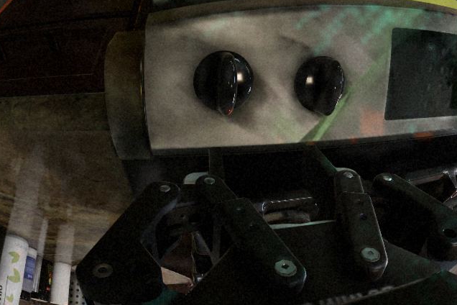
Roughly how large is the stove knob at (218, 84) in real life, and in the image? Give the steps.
Physical size ≈ 4.6 cm
Edge pixels: (201, 102), (244, 59)
Size in pixels = √((244 - 201)² + (102 - 59)²) = 61 px
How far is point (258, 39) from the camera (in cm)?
22.0
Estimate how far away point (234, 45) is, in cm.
22.0
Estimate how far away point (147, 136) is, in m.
0.220
